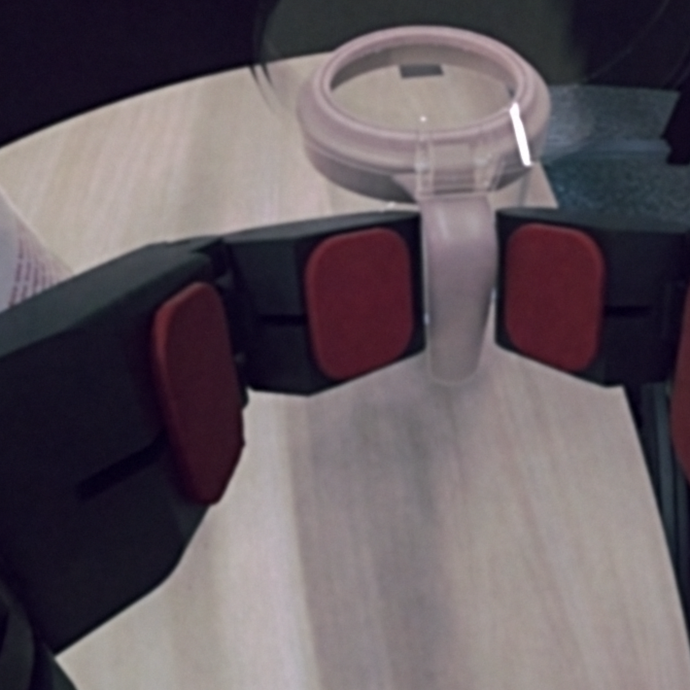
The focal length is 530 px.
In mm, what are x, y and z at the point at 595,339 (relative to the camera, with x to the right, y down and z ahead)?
(56, -2, 110)

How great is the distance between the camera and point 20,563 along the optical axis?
57 millimetres

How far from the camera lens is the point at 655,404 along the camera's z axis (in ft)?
2.087

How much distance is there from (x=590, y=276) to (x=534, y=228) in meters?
0.019

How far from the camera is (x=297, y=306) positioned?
119 mm

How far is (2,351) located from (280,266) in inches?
2.73

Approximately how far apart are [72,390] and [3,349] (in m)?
0.010

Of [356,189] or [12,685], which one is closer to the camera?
[12,685]

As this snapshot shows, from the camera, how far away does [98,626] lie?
0.215 ft

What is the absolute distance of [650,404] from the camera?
2.164 ft

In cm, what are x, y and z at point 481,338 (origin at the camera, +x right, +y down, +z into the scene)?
(4.0, -0.2, 15.5)

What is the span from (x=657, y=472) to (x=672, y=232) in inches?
24.94

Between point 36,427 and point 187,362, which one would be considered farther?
point 187,362

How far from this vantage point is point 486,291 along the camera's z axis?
5.30 inches

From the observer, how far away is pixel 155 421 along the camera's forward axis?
7.2cm

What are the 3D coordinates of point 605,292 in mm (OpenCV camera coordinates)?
(57, -13, 107)

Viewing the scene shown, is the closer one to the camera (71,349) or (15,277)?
(71,349)

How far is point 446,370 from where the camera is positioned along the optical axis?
16.6 cm

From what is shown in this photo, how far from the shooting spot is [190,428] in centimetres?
7.8

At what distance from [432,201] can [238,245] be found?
0.157 feet

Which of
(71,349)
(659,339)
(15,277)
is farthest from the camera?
(15,277)

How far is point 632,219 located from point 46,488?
136 millimetres

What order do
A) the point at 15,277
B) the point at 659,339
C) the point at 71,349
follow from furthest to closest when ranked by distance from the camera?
the point at 15,277, the point at 659,339, the point at 71,349
